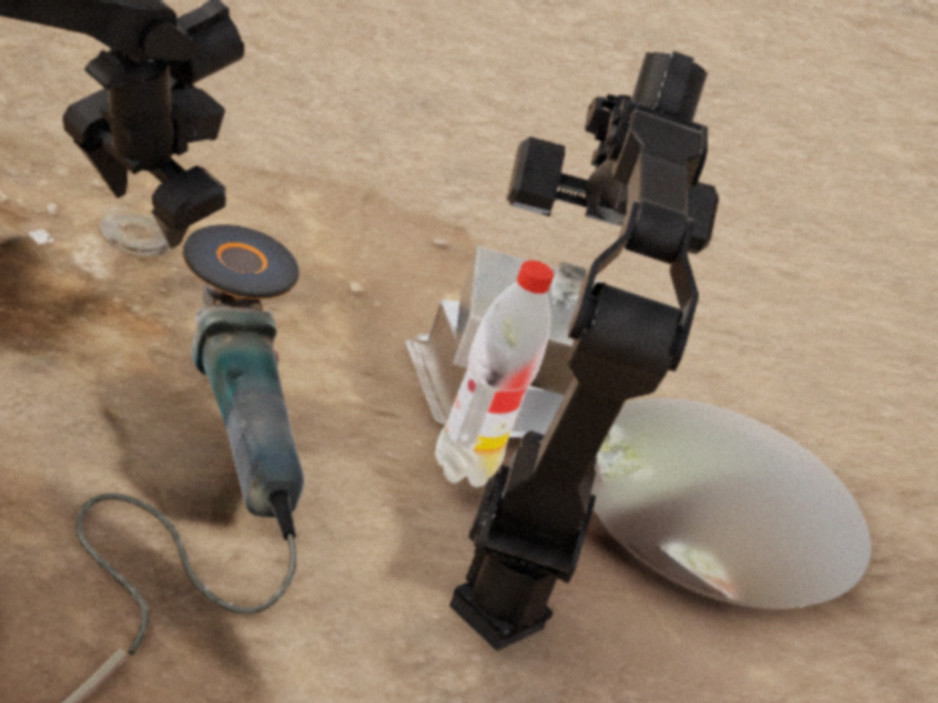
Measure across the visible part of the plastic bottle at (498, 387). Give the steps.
Physical size ≈ 5.5 cm
Opposite edges: (465, 374), (523, 397)
Apparent size = √((523 - 465)² + (397 - 374)²) = 62 px
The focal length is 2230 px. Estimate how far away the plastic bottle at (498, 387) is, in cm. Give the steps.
Distance from the camera = focal length · physical size / apparent size = 2230 · 5.5 / 62 = 197.8 cm
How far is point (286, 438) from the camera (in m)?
1.93
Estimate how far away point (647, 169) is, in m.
1.74
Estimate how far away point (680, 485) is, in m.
2.07
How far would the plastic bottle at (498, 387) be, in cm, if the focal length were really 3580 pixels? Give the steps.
Distance from the camera = focal length · physical size / apparent size = 3580 · 5.5 / 62 = 317.6 cm
